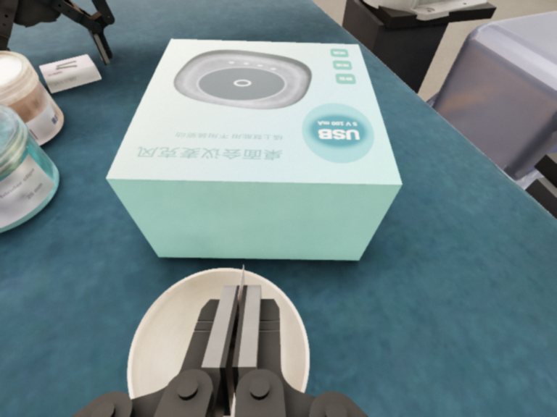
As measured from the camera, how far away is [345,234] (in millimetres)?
209

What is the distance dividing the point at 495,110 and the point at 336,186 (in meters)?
0.438

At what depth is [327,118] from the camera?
7.72 inches

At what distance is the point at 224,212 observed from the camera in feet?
0.617

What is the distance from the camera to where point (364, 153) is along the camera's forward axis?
17.8 centimetres

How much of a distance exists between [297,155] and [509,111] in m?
0.433

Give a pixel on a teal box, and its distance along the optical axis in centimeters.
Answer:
[264, 181], 16.3 centimeters

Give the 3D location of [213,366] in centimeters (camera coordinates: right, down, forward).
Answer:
(-1.8, 4.4, 8.3)

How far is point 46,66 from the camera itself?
0.373 m

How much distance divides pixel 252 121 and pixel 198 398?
0.157 metres

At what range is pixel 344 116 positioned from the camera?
7.79 inches

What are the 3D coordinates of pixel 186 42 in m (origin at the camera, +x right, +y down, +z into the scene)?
(-0.078, -0.141, 0.254)

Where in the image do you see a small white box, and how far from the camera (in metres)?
(88, 72), 0.378 metres

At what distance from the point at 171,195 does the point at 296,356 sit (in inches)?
4.32

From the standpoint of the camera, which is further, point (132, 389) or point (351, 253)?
point (351, 253)

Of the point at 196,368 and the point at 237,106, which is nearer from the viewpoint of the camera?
the point at 196,368

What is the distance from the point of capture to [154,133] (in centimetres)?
18.4

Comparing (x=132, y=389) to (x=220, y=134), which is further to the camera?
(x=220, y=134)

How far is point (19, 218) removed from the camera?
24.6 centimetres
